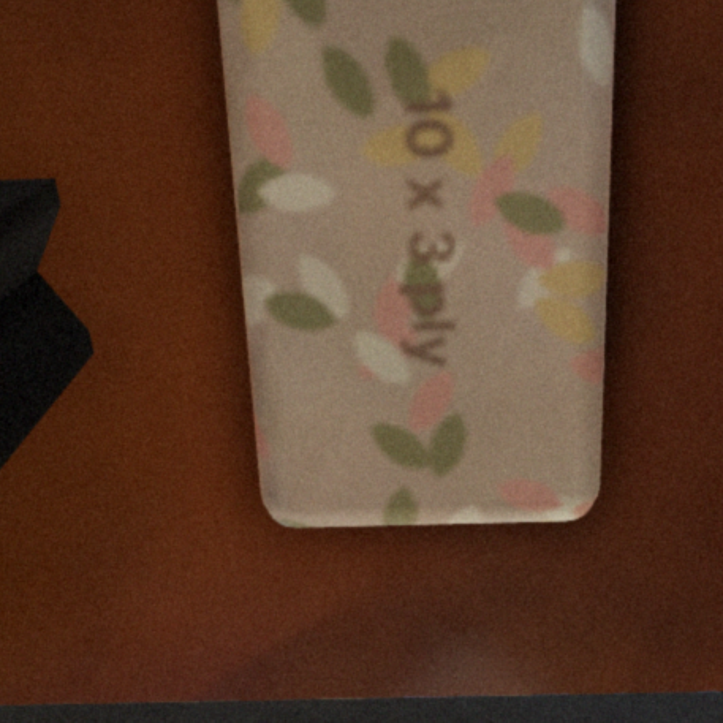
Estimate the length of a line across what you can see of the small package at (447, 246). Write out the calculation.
Real size ≈ 5.9 cm
Opposite edges: (239, 246), (607, 246)
Size in pixels = 607 - 239 = 368 px
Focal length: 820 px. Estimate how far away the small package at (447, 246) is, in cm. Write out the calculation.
Distance from the camera = focal length * real size / size in pixels = 820 * 5.9 / 368 = 13.1 cm
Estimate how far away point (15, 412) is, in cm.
8.1
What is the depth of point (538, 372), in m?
0.136
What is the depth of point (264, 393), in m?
0.138
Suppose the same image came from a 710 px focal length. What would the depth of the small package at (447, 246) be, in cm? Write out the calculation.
Distance from the camera = focal length * real size / size in pixels = 710 * 5.9 / 368 = 11.4 cm
